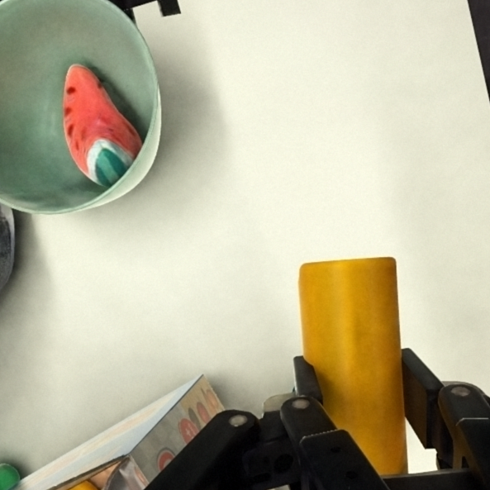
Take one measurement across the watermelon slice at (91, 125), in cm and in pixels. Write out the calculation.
True size ≈ 4.9 cm
Edge pixels: (67, 143), (115, 108)
Apparent size = √((115 - 67)² + (143 - 108)²) = 59 px
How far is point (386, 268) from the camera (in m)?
0.15
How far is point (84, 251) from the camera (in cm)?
41.0
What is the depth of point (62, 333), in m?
0.41
